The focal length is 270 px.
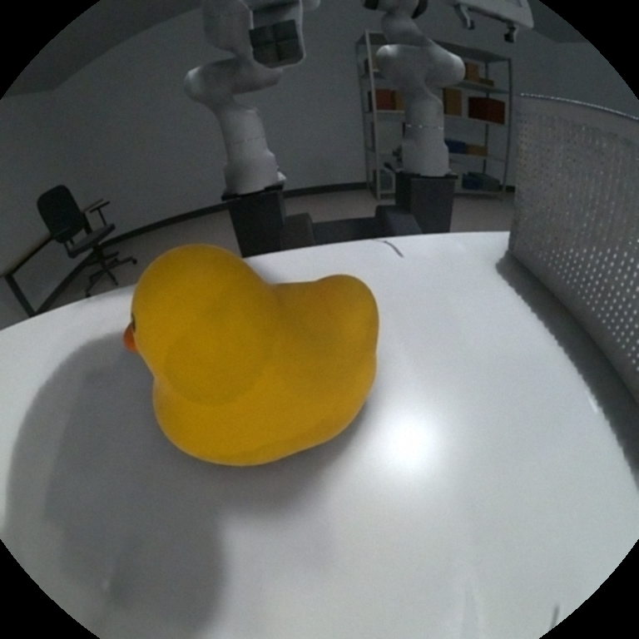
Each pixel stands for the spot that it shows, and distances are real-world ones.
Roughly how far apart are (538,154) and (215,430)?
0.736 ft

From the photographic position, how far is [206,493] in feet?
0.251

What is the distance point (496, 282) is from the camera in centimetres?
14.7

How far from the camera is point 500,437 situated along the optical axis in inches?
3.10

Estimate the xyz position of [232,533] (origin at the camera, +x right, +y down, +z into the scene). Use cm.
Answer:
(-2.9, 7.1, 6.6)

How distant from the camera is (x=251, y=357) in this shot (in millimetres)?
67

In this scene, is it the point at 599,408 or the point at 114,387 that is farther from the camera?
the point at 114,387

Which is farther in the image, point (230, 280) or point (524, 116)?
point (524, 116)

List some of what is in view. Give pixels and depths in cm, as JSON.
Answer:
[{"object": "yellow duck toy", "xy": [281, 392], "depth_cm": 7.0}]

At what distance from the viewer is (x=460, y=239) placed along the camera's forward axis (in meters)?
0.194

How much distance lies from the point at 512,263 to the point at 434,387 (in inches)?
5.37

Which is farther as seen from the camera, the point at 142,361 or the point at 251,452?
the point at 142,361

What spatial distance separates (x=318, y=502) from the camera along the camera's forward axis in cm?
7.4

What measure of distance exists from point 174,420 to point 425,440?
0.280 ft

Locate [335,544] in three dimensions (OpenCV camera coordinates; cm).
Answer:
(0.5, 7.0, 6.2)

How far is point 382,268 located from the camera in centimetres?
17.0

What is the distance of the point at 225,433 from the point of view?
2.68 inches

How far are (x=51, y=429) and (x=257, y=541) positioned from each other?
146 mm
